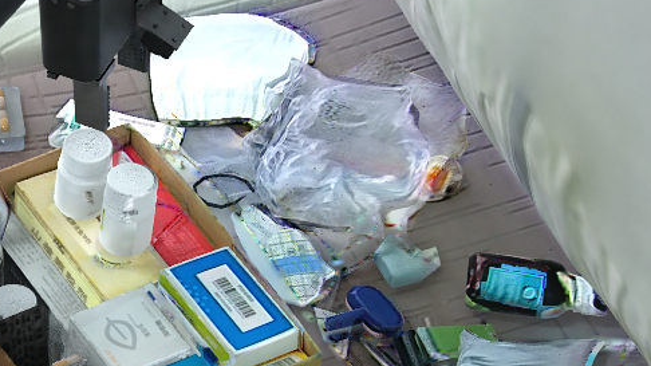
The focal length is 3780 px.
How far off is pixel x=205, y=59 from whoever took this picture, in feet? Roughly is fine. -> 10
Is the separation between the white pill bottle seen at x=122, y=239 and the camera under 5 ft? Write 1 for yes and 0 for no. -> 0
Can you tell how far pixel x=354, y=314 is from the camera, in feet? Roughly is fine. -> 9
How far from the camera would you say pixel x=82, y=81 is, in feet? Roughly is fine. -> 8
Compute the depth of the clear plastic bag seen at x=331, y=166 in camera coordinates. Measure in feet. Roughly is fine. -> 9
